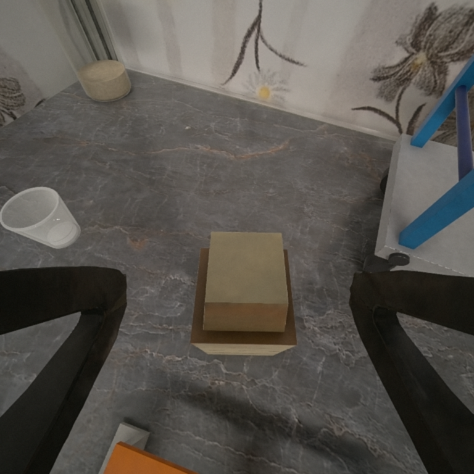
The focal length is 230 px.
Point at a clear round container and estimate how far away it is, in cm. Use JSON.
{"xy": [75, 36], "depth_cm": 27.8}
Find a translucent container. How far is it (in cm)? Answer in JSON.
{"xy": [52, 217], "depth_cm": 18.8}
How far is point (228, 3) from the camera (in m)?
0.309
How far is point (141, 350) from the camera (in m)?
0.177
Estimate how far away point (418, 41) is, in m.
0.263
